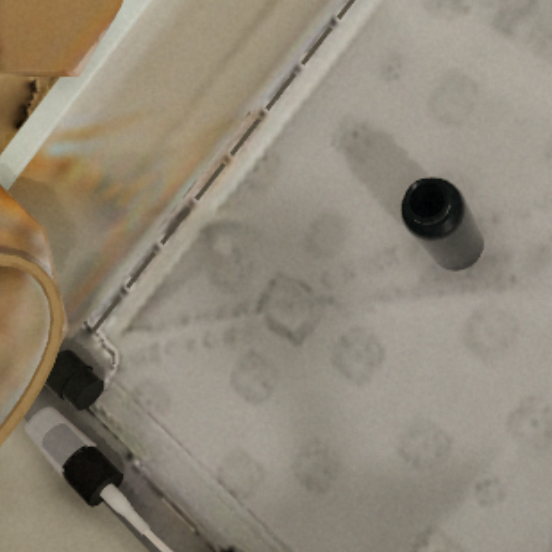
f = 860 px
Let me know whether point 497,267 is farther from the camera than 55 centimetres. No.
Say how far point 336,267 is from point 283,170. 4.2 centimetres.
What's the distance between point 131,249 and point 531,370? 15.2 centimetres.
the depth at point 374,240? 30.1 centimetres.
